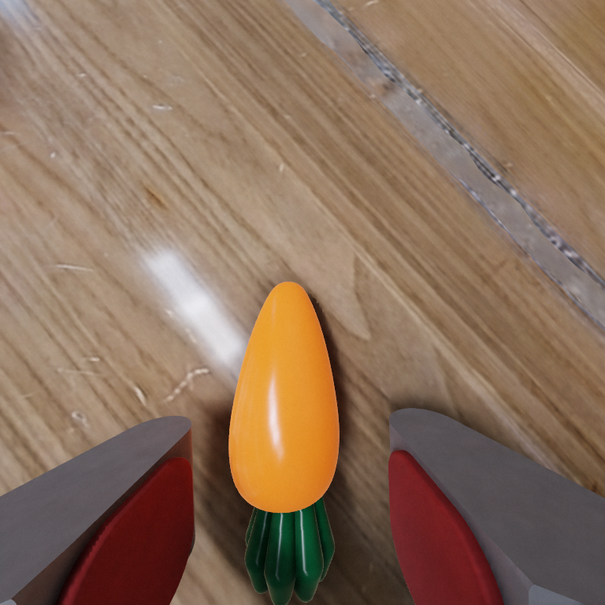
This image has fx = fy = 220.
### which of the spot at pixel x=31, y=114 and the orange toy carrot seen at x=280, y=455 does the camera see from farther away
The spot at pixel x=31, y=114.

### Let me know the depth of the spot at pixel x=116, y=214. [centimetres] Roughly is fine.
10 cm.

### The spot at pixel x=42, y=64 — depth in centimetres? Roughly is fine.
11 cm.

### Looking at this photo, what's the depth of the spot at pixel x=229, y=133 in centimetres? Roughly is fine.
11 cm.

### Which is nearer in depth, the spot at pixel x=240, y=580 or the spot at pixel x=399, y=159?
The spot at pixel x=240, y=580.

